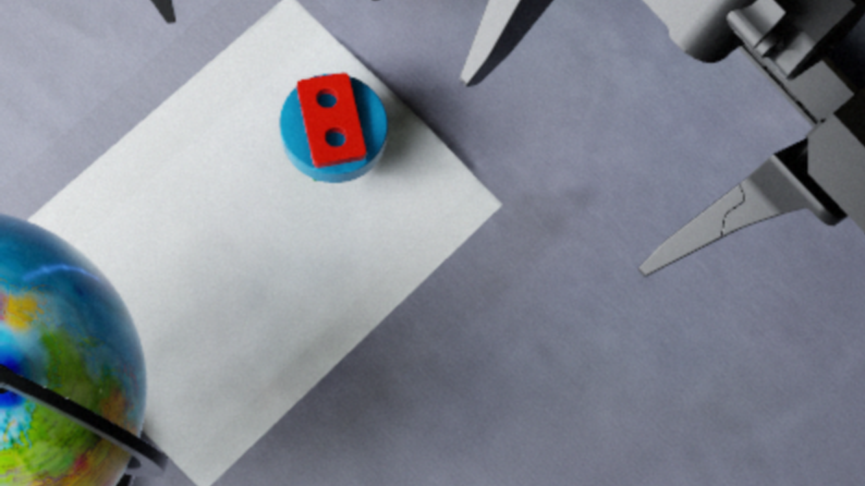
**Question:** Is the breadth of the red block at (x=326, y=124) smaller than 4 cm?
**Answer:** yes

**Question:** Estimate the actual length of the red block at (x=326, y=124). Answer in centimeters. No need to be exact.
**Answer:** 4 cm

